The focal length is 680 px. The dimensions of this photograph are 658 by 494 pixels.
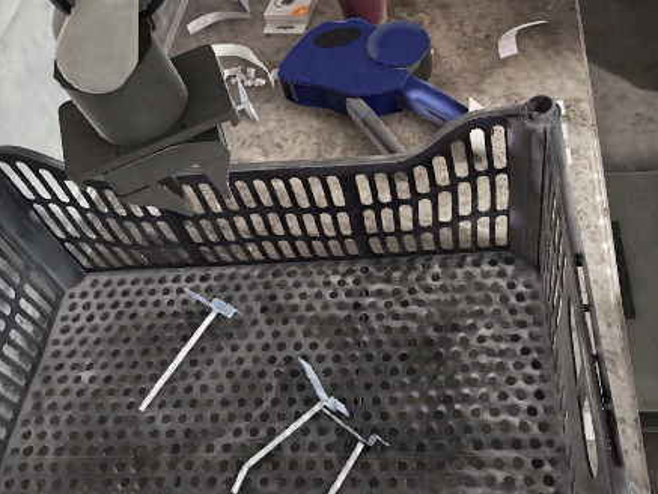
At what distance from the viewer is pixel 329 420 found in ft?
1.862

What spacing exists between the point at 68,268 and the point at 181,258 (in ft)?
0.376

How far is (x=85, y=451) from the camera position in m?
0.602

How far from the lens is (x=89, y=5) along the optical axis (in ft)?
1.005

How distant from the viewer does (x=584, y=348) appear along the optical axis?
0.367 meters

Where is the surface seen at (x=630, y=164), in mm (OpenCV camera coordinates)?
(699, -189, 1517)

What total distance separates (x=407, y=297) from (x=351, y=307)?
5.2 cm

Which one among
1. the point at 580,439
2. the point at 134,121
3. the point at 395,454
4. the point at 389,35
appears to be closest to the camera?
the point at 134,121

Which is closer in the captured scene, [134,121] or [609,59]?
[134,121]

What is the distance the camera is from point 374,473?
0.535m

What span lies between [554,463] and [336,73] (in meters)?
0.456

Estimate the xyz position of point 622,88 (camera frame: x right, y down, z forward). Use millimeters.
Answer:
(746, -403, 1652)

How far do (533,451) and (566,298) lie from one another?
15.0cm

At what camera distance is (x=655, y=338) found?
3.565 feet

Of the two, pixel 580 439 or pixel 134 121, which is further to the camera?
pixel 580 439

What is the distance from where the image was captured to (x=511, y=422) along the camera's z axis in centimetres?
53.2

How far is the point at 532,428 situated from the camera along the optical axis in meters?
0.526
